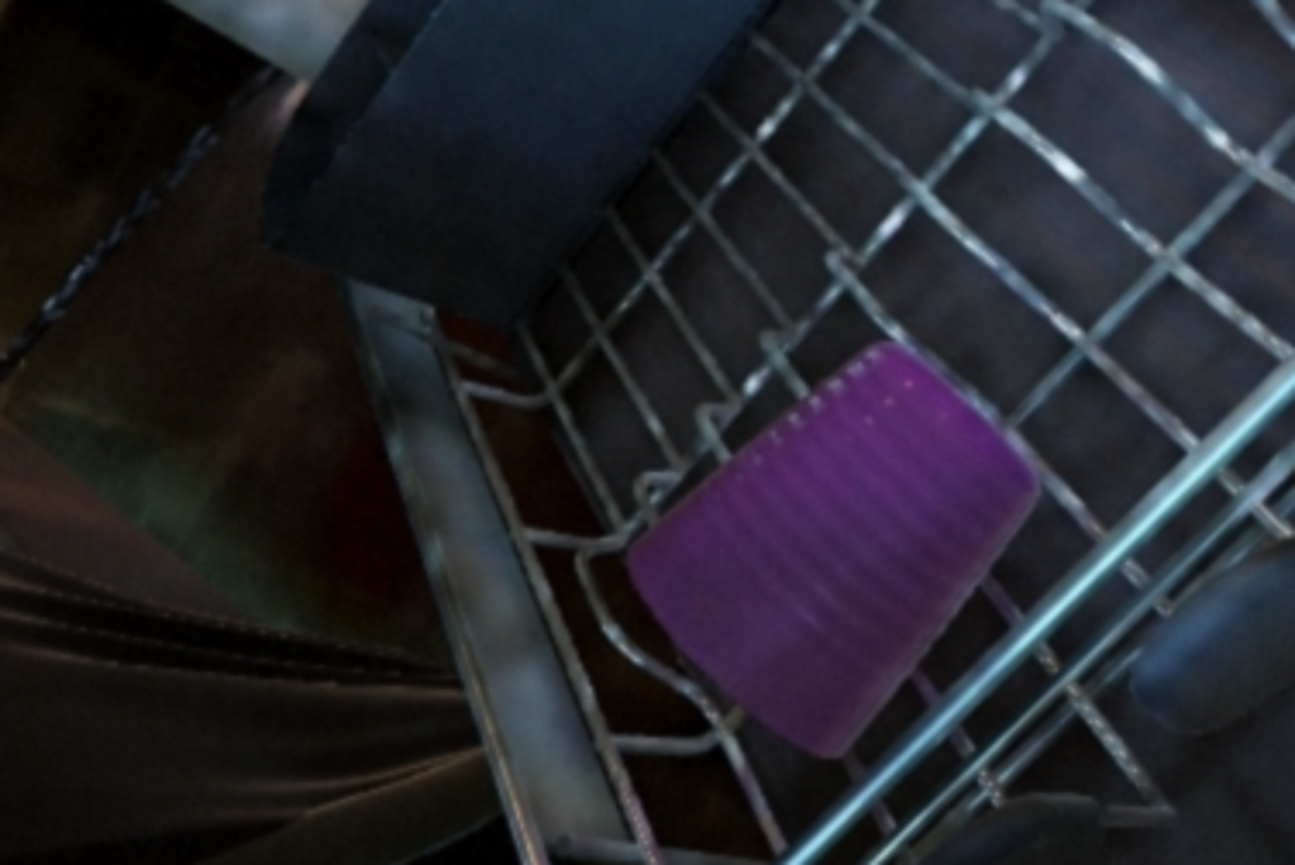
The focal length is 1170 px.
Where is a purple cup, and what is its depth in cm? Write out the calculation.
Location: (924, 494)
Opposite edges: (708, 678), (975, 410)
Size in the image = √((975 − 708)² + (678 − 410)²) = 378 px
True size ≈ 8.6 cm
Distance from the camera = focal length × true size / size in the image = 1170 × 8.6 / 378 = 26.6 cm
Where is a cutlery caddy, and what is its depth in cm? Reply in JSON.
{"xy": [508, 163], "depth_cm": 44.0}
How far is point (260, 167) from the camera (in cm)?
91.1
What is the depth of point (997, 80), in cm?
39.4
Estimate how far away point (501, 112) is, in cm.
42.4
